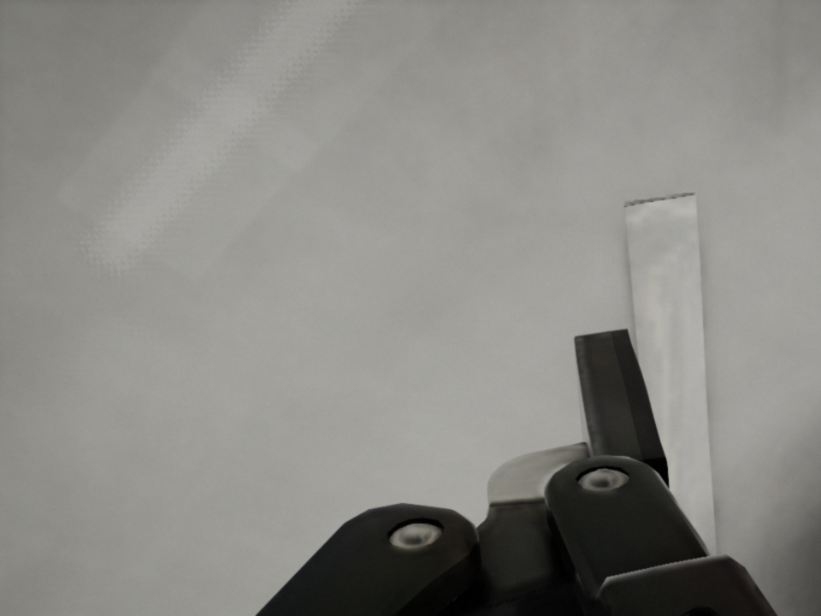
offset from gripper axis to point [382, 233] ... 5 cm to the left / 0 cm up.
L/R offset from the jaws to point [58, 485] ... 12 cm to the left.
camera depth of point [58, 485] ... 25 cm.
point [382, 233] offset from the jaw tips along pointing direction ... 6 cm.
